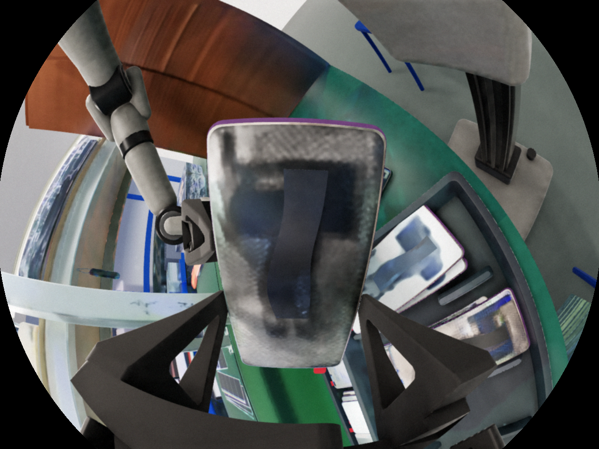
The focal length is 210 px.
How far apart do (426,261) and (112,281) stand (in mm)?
859

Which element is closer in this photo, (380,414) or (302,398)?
(380,414)

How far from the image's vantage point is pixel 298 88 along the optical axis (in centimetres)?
47.2

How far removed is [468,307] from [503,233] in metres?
0.100

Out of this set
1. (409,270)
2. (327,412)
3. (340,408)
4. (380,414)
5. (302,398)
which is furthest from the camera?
(302,398)

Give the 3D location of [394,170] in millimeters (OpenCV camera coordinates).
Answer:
(146, -84, 291)

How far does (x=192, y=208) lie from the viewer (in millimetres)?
169

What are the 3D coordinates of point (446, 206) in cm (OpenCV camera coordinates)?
(16.7, -2.0, 19.5)

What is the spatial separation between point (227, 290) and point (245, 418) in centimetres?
88.8

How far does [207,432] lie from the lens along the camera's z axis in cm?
2.3

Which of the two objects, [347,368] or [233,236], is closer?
[233,236]

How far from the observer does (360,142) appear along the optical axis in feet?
0.254

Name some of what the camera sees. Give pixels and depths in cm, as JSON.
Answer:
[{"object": "phone screen panel", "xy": [302, 229], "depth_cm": 8.9}]

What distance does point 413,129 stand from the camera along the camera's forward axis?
0.871 feet

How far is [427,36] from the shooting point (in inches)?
4.09

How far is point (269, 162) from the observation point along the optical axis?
80mm

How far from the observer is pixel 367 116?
0.335 meters

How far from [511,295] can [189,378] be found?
0.851ft
